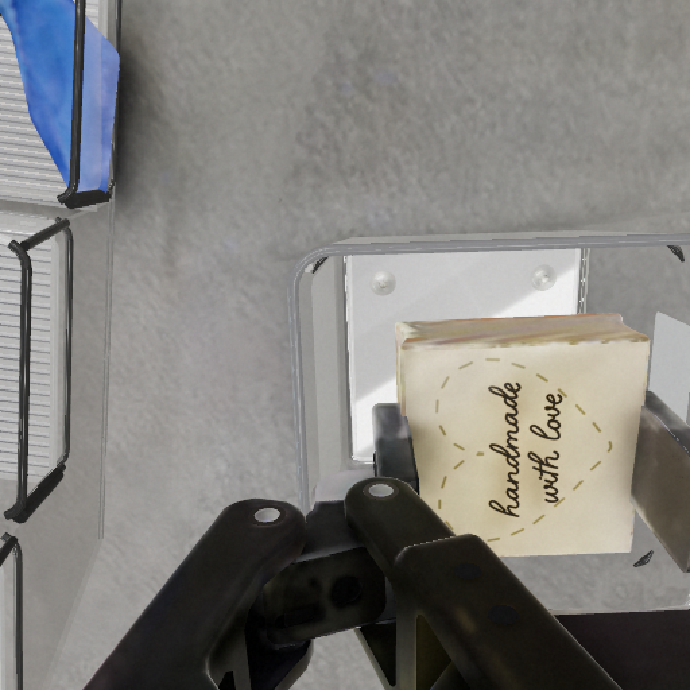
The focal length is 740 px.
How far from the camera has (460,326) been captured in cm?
16.1

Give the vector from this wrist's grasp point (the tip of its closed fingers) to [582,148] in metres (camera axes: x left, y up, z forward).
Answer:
(-0.036, 0.081, 0.060)

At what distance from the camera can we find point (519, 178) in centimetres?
23.1

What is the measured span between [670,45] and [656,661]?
0.193 meters

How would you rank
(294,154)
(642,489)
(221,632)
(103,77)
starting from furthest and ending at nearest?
(294,154)
(103,77)
(642,489)
(221,632)

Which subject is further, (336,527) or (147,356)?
(147,356)

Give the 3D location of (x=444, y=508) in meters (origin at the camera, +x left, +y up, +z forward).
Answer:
(-0.022, -0.036, 0.161)

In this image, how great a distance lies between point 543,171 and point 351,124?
6.2 centimetres

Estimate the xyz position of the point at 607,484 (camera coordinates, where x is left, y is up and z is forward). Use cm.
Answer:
(-5.6, -3.0, 15.9)

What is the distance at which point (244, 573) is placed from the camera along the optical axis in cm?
10.1

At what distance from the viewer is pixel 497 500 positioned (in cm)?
16.0

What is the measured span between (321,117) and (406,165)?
3.0 cm

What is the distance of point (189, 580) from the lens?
0.100 meters

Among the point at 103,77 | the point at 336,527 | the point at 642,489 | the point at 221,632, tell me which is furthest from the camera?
the point at 103,77

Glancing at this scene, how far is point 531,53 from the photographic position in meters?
0.220

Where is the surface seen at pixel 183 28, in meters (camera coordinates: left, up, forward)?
(0.048, 0.094, 0.220)

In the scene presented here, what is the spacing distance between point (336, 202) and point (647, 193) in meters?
0.097

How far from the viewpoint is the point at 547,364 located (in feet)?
0.493

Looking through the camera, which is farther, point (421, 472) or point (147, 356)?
point (147, 356)

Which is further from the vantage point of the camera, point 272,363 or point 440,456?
point 272,363

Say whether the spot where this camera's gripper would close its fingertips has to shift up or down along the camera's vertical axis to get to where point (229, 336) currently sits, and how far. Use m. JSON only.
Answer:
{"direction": "up", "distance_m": 0.023}

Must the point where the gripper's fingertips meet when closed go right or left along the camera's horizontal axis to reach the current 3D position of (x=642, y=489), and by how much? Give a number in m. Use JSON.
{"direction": "right", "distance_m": 0.024}

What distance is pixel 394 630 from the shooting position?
0.121 metres

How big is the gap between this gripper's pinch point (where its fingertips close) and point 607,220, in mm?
100

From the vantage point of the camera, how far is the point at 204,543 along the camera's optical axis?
0.108 m

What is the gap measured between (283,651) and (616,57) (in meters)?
0.191

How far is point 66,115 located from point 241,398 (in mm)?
104
